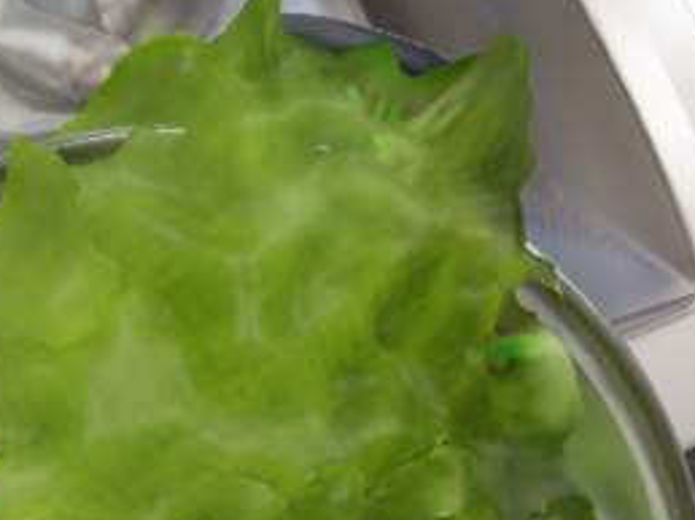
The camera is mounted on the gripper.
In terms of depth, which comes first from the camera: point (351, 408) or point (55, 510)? point (55, 510)
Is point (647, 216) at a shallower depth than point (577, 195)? Yes
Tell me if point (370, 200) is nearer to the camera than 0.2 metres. Yes
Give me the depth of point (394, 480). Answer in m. 0.15
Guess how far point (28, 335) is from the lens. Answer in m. 0.14
